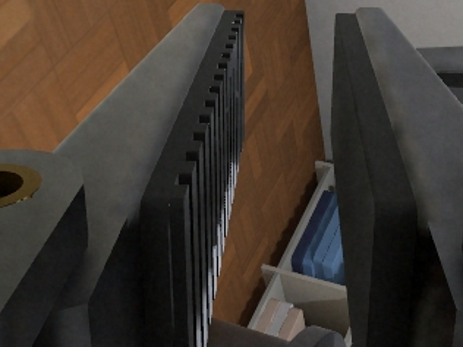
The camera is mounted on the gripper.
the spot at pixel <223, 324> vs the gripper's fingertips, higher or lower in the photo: lower
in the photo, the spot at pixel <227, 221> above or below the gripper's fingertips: below
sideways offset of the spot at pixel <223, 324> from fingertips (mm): left: 49
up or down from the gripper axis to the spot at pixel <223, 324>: down
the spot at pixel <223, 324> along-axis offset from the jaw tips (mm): 295
